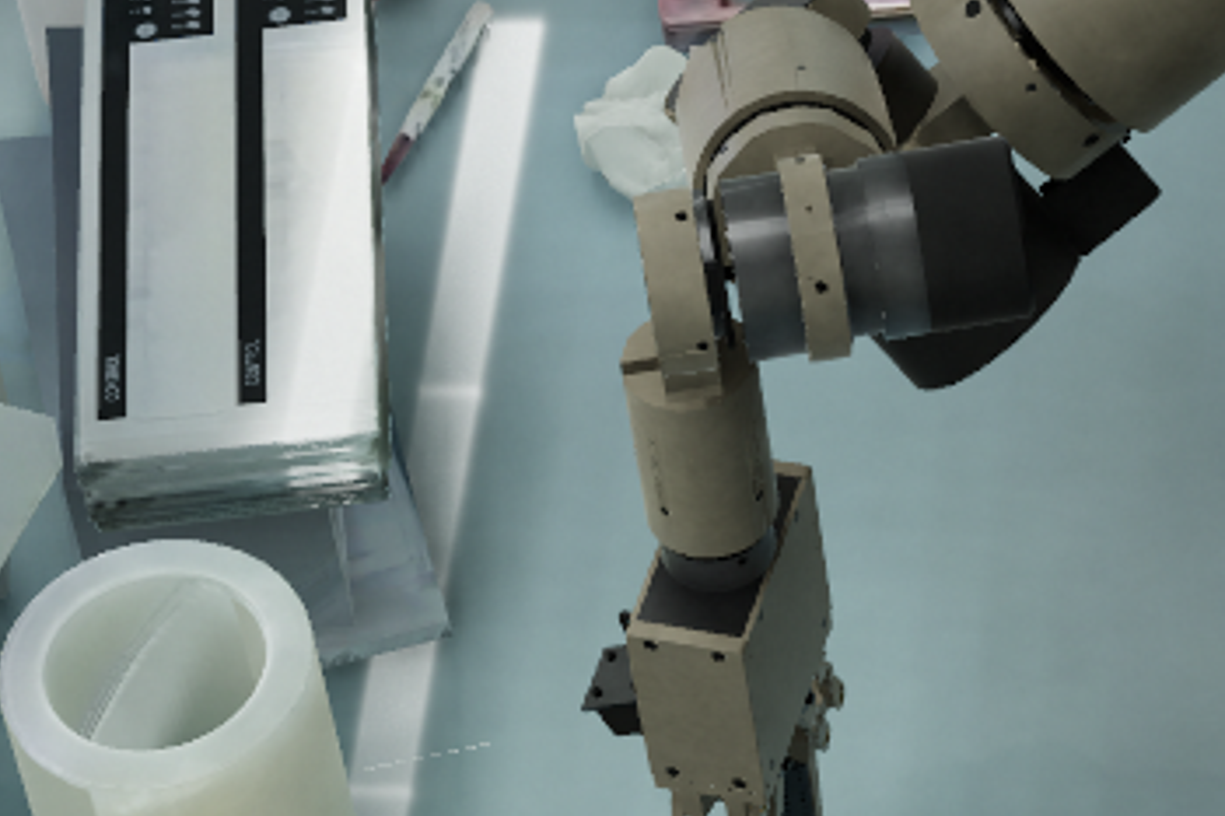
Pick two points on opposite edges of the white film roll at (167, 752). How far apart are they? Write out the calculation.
Actual size ≈ 11.0 cm
Endpoints: (24, 787), (332, 714)
Size in pixels = sqrt((332 - 24)^2 + (787 - 714)^2) = 317 px
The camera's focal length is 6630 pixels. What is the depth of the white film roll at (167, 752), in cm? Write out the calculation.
Depth = focal length * actual size / size in pixels = 6630 * 11.0 / 317 = 230.1 cm
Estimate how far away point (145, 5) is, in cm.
251.2
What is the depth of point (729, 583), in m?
2.14
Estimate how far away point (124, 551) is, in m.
2.33
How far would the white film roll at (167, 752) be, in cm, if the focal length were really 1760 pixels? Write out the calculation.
Depth = focal length * actual size / size in pixels = 1760 * 11.0 / 317 = 61.1 cm
